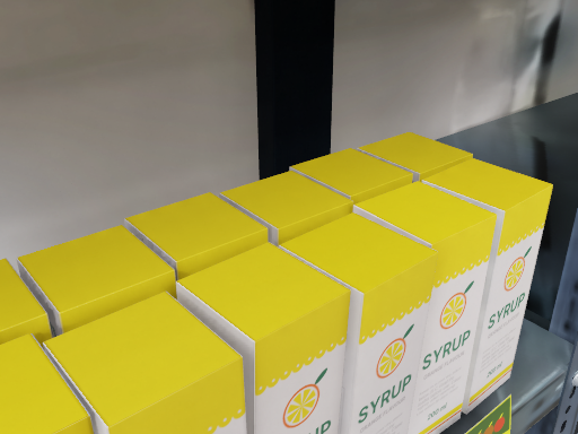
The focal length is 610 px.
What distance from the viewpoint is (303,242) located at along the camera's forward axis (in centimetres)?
32.7

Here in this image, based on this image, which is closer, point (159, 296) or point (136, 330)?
point (136, 330)

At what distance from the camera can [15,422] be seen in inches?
8.44

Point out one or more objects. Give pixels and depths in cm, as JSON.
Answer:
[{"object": "syrup carton", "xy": [397, 266], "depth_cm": 30.6}]

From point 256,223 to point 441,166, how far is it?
15.0 cm

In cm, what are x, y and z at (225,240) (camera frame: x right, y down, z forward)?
(-3.4, 1.2, 33.0)

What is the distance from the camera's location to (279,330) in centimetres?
26.2

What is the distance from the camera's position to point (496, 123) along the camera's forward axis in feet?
3.281

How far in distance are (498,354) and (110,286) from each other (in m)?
0.282

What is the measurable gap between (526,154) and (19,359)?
0.793 m

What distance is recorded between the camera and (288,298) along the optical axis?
0.922ft

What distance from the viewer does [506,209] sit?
362mm

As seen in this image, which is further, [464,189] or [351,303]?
[464,189]

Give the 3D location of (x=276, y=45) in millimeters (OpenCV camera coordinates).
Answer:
(-14, -180, 646)

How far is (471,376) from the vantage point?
0.420m

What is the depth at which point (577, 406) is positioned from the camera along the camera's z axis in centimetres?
51.9

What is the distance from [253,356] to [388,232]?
117 mm

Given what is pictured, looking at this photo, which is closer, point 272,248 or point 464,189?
point 272,248
